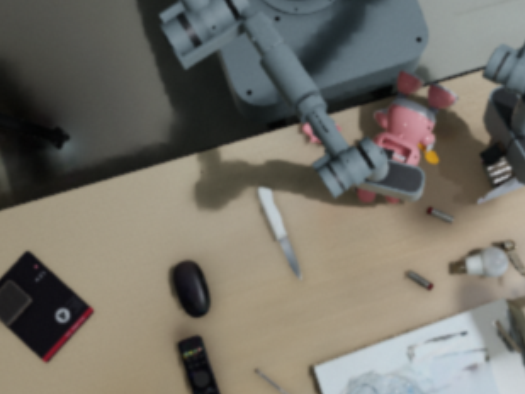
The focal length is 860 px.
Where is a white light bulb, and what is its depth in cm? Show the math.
Location: (493, 258)
Opposite edges: (455, 261), (507, 261)
Size in pixels = 507 - 455 = 52 px
Real size ≈ 9.0 cm
Depth = focal length × real size / size in pixels = 860 × 9.0 / 52 = 148.8 cm
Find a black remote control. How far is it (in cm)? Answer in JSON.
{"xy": [201, 369], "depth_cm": 150.8}
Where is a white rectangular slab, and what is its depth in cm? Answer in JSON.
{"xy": [524, 382], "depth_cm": 150.1}
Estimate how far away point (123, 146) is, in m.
2.392
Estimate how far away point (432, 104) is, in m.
1.516
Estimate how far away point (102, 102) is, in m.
2.417
